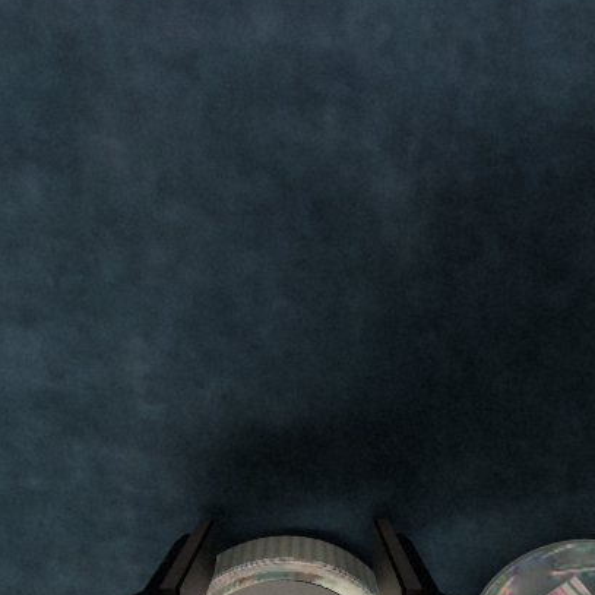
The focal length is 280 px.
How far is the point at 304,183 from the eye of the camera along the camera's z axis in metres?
0.108

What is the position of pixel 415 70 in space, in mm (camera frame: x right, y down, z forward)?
(43, -82, 103)

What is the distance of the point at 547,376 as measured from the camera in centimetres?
11.3

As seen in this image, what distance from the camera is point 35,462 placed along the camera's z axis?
0.123 meters

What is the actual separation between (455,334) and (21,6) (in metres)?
0.201

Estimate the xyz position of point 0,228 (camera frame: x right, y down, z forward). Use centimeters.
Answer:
(-11.6, -2.6, 11.3)

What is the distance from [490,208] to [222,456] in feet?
0.492

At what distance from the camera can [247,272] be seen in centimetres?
11.2

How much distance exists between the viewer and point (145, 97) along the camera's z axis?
0.349 ft

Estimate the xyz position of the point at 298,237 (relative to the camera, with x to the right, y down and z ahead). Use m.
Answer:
(0.001, -0.023, 0.110)

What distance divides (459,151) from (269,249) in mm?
80

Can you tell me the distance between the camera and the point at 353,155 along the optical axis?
0.107m

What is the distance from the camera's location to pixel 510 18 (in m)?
0.101

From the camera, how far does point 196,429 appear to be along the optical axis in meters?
0.119

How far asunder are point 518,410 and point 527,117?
0.115 meters

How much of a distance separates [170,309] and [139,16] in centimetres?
10.5

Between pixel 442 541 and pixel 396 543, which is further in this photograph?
pixel 442 541

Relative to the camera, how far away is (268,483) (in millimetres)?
121

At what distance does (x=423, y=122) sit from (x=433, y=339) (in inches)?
3.28
